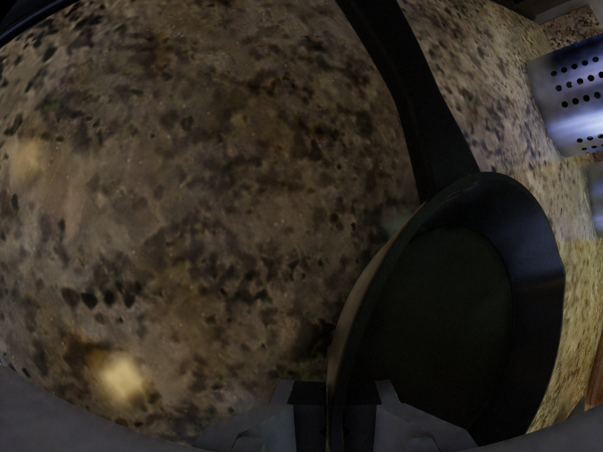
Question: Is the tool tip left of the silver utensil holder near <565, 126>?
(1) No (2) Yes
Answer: (2) Yes

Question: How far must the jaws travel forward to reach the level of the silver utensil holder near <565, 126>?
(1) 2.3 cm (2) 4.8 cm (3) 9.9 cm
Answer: (3) 9.9 cm

